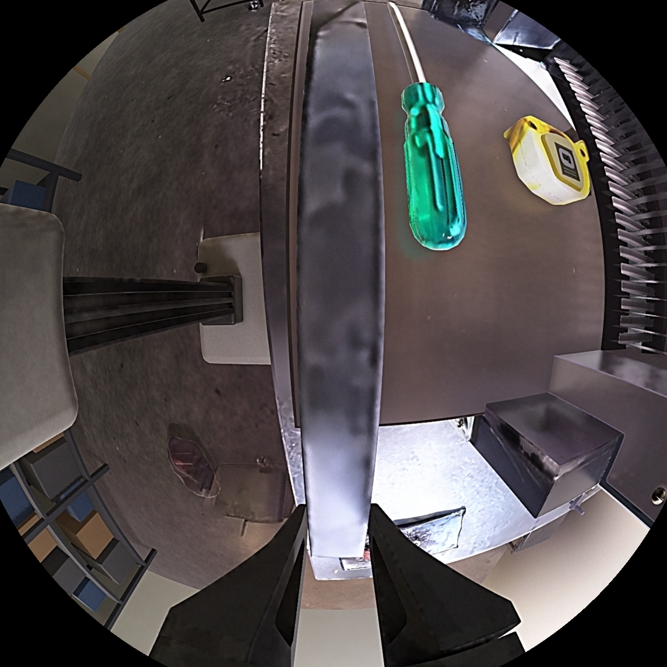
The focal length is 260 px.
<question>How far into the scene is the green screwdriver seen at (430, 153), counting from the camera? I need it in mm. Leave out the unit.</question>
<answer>84</answer>
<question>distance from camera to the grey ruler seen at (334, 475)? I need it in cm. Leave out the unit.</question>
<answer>8.7</answer>
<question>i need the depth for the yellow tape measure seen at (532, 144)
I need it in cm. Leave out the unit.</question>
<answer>8.0</answer>
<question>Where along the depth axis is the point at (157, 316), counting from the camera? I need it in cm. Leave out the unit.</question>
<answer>39.7</answer>
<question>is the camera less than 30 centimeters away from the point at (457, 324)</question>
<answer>yes</answer>
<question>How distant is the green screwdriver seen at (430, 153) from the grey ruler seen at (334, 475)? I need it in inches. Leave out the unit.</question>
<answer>5.3</answer>
